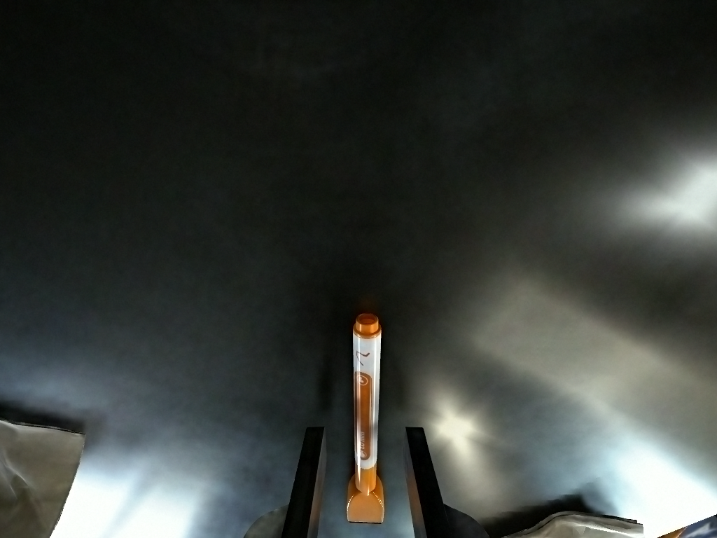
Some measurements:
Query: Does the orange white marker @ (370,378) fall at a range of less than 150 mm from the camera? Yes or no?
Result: yes
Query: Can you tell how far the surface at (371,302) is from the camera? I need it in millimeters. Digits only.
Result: 86
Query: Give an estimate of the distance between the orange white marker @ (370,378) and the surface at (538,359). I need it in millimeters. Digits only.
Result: 72
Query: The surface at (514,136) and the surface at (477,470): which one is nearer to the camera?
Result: surface at (514,136)
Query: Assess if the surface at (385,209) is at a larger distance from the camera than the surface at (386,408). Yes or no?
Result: no
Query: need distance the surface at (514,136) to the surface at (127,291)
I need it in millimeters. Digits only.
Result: 141
